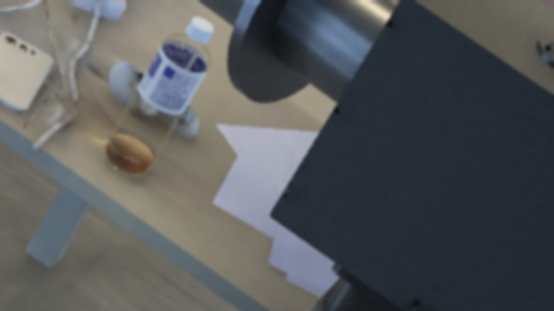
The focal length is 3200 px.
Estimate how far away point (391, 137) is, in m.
3.147
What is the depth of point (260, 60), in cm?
322.5
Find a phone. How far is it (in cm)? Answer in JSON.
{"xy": [19, 71], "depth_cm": 395.8}
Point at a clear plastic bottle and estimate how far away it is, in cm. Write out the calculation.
Location: (171, 63)
Edge pixels: (135, 92), (179, 117)
Size in the image = √((179 - 135)² + (117 - 92)²) = 51 px
Actual size ≈ 6.1 cm
Depth = focal length × actual size / size in the image = 3200 × 6.1 / 51 = 382.7 cm
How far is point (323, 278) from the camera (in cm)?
390.6
